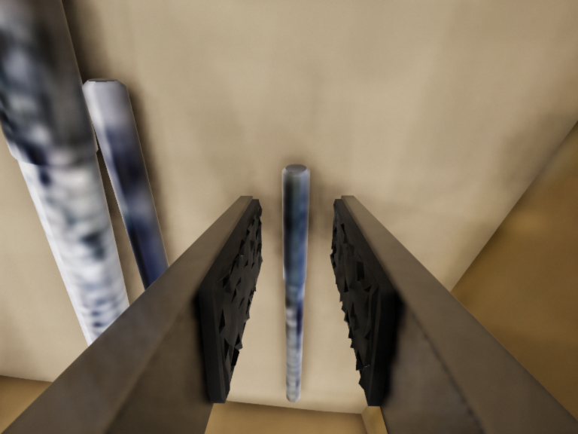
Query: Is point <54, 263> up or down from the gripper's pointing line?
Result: down
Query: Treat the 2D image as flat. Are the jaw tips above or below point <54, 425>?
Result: above
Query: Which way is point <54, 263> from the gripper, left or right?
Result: left
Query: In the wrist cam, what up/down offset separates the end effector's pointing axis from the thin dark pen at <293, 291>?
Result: 2.7 centimeters down
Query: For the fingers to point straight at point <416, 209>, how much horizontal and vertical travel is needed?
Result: 4.0 centimeters right, 0.5 centimeters up
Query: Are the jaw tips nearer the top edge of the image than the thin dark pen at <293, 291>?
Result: yes
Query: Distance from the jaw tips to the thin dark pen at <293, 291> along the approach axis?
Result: ~0.7 centimeters
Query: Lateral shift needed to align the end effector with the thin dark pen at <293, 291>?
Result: 0.1 centimeters left
